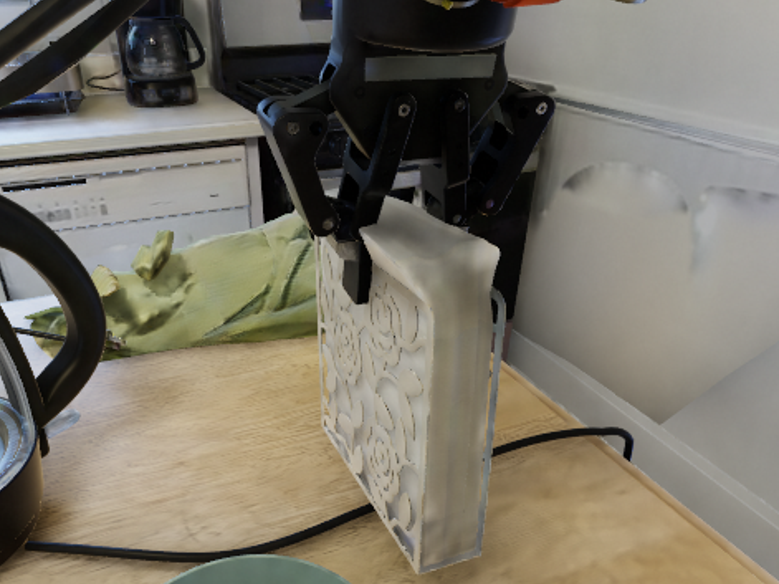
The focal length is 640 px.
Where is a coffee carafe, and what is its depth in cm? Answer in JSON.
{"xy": [144, 35], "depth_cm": 164.7}
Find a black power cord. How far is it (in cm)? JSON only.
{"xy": [159, 558], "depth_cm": 38.0}
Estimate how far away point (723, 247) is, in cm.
144.1
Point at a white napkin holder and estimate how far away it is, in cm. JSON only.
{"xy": [376, 449], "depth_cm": 36.8}
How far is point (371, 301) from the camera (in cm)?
33.3
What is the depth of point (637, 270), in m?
1.683
